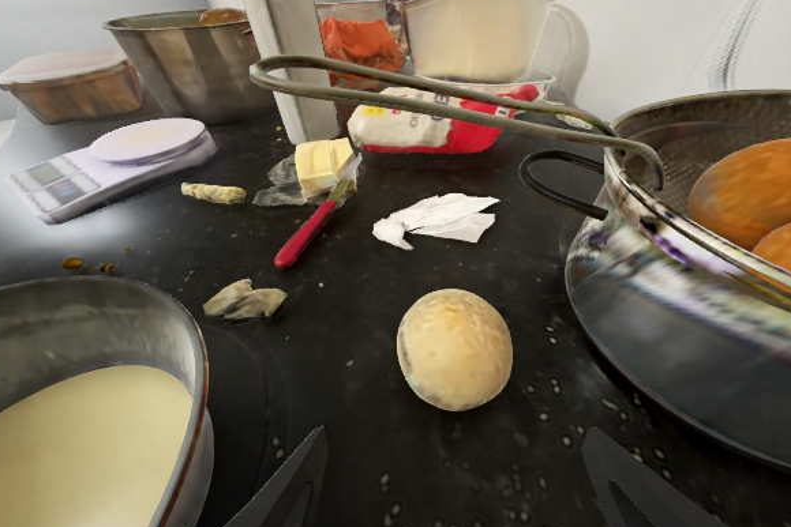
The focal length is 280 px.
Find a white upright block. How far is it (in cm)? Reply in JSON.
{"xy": [285, 6], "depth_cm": 34.8}
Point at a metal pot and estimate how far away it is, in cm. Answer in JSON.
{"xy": [771, 405], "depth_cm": 13.7}
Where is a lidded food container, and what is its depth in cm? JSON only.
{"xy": [119, 97], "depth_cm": 55.5}
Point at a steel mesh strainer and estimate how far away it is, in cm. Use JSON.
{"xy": [678, 170], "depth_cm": 24.7}
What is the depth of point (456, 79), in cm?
48.8
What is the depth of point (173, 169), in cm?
39.0
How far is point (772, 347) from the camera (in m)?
0.124
